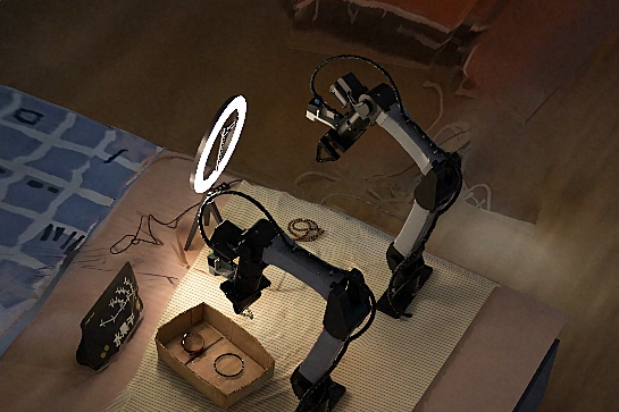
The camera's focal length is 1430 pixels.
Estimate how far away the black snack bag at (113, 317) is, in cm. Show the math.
Physical size ≈ 23.6 cm
Endpoints: (79, 364), (137, 286)
Size in the image = √((137 - 79)² + (364 - 286)²) = 97 px
Distance from the camera = focal length × physical size / size in the image = 1430 × 23.6 / 97 = 347.9 cm
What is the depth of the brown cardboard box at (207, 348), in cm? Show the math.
Physical size ≈ 26.6 cm
Endpoints: (171, 319), (256, 388)
Size in the image = √((256 - 171)² + (388 - 319)²) = 109 px
Distance from the camera = focal length × physical size / size in the image = 1430 × 26.6 / 109 = 349.0 cm
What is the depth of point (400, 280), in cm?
354.4
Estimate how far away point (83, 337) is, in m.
3.217
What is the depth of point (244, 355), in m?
3.367
